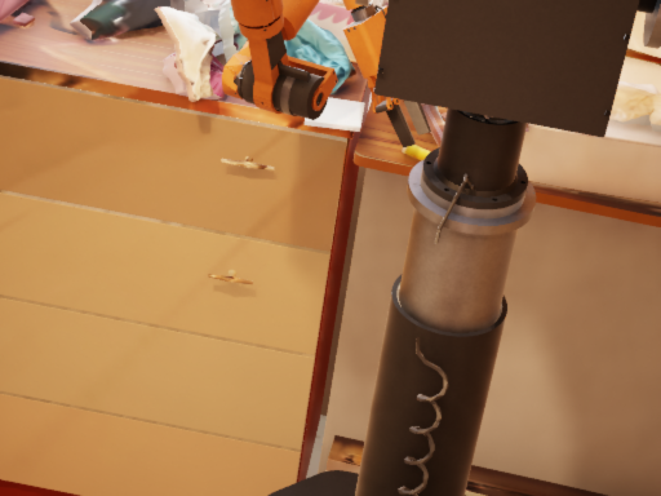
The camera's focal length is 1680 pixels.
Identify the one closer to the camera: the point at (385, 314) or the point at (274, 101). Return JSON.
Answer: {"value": "point at (274, 101)"}
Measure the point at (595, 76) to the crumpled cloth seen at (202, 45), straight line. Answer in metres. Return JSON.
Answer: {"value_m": 0.82}
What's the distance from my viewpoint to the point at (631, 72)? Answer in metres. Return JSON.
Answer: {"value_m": 2.75}
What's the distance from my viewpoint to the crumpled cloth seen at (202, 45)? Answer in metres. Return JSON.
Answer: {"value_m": 2.57}
